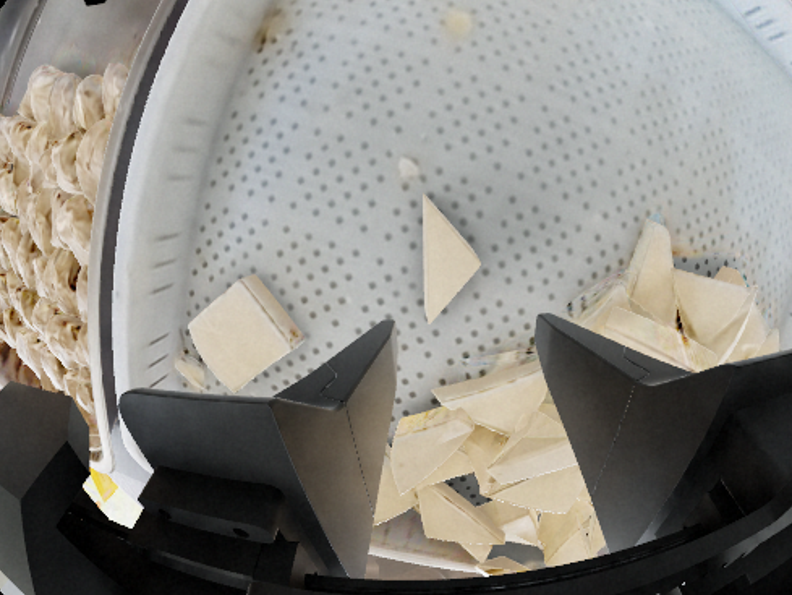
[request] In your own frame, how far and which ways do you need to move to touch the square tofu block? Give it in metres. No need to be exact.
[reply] left: 0.11 metres, then down: 0.04 metres, then forward: 0.06 metres
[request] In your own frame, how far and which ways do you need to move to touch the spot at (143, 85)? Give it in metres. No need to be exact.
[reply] left: 0.17 metres, then up: 0.11 metres, then forward: 0.08 metres
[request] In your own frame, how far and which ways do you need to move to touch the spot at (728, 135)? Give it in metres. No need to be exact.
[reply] right: 0.19 metres, then up: 0.09 metres, then forward: 0.09 metres
